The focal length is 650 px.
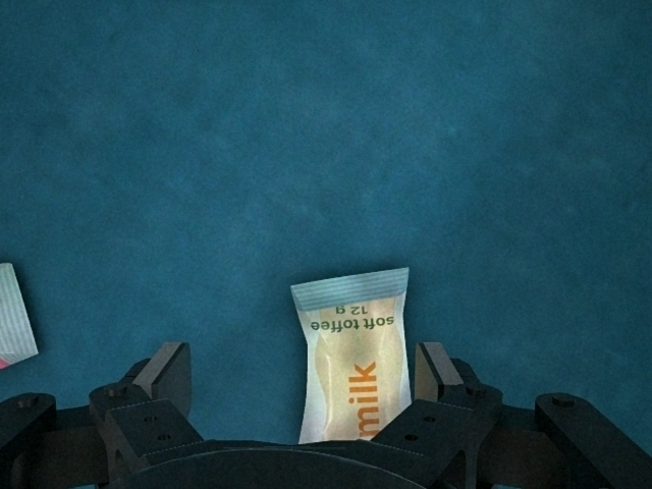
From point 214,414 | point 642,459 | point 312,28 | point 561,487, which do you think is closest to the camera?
point 642,459

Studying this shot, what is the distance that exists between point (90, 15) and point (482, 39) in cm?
13.4

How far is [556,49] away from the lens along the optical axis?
225mm

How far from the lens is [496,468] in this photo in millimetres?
147

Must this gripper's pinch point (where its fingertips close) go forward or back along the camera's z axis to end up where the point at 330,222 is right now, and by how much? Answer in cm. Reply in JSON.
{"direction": "forward", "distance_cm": 3.5}

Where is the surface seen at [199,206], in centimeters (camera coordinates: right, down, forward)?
(-4.5, -1.4, 23.2)

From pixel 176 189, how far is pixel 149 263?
0.029 m

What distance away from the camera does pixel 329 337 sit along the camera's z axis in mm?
225

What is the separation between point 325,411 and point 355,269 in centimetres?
5.1

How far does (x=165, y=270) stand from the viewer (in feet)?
0.772

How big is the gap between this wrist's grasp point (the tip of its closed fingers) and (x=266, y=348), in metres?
0.045

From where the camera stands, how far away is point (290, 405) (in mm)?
244

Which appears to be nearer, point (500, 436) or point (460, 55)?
point (500, 436)

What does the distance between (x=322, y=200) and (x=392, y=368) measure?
6.4cm

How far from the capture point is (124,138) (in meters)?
0.228

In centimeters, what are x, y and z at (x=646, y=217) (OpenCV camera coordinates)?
(11.5, -1.0, 23.4)

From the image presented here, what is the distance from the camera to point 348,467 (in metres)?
0.068

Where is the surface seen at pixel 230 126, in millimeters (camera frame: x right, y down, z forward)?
(-33, -41, 228)

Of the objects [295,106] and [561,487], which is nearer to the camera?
[561,487]

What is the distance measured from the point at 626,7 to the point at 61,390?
0.243m

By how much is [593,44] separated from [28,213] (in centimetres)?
20.6

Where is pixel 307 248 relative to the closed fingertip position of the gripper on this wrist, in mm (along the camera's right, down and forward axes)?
(0, -38, 37)

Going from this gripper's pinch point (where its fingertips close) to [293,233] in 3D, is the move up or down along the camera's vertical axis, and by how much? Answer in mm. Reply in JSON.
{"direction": "up", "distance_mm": 43}

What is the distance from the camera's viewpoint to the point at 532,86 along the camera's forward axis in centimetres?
22.7

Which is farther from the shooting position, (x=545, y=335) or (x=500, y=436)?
(x=545, y=335)

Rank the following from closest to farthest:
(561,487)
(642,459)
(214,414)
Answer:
1. (642,459)
2. (561,487)
3. (214,414)

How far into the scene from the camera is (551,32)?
224 millimetres
